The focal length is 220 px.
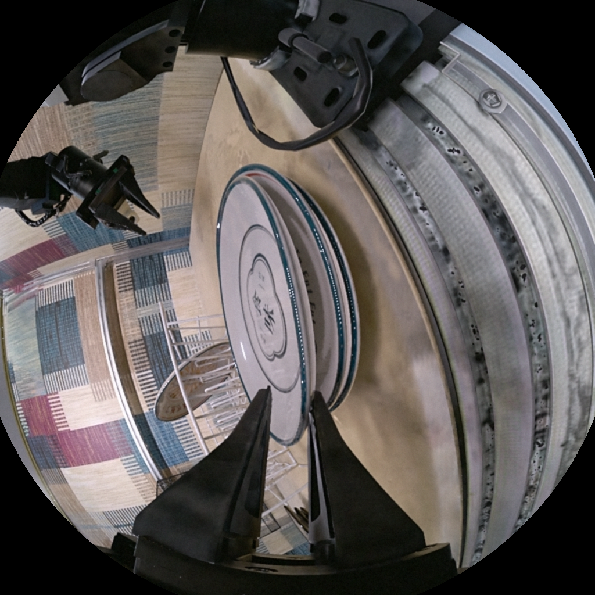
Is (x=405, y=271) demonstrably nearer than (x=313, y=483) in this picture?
No

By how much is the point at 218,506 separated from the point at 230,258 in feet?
0.706

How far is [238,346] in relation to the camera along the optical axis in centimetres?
23.9

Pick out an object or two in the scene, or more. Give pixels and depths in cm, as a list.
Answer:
- round plate (276, 310): 14.5 cm
- white dish rack (204, 445): 17.8 cm

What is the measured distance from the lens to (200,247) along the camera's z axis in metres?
0.517

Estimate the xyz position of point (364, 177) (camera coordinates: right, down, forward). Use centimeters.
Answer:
(3.9, -6.9, 11.0)

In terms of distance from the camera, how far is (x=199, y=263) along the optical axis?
57.9cm

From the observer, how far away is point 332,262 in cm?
8.5

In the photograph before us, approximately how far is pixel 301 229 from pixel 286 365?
0.293 feet

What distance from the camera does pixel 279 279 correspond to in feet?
0.437

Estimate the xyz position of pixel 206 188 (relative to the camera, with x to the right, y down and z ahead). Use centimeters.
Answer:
(-17.6, -21.1, 36.7)

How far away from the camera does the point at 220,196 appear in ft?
0.974

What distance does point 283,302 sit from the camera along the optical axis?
0.133 metres

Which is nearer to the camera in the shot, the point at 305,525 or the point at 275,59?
the point at 275,59

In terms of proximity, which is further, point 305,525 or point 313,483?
point 305,525

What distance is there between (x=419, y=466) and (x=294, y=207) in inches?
7.04

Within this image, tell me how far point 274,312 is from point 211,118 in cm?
38.3

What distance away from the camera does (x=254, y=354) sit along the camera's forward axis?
0.714 ft
